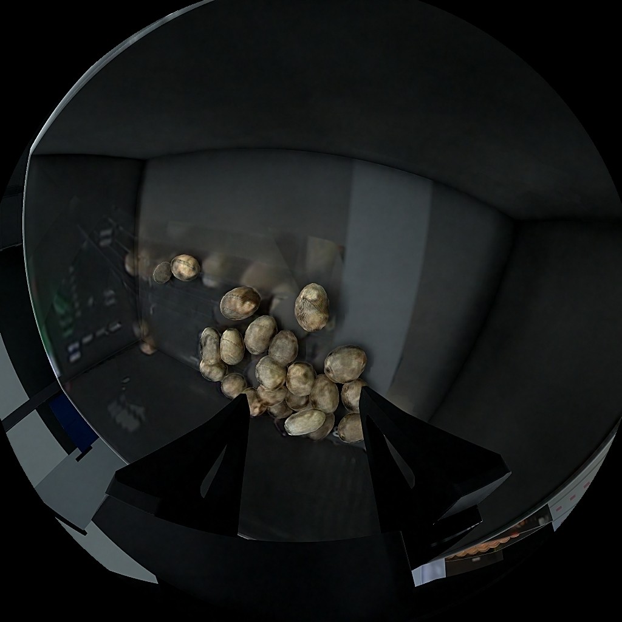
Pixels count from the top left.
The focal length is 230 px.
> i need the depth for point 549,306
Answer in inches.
4.6 inches.
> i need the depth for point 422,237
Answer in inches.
8.6 inches.
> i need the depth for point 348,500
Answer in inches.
8.4 inches.
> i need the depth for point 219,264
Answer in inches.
11.4 inches.
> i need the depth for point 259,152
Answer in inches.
8.9 inches.
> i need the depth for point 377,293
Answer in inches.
10.0 inches.
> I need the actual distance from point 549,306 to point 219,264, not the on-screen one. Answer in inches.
14.8 inches.
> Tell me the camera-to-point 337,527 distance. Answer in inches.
6.9 inches.
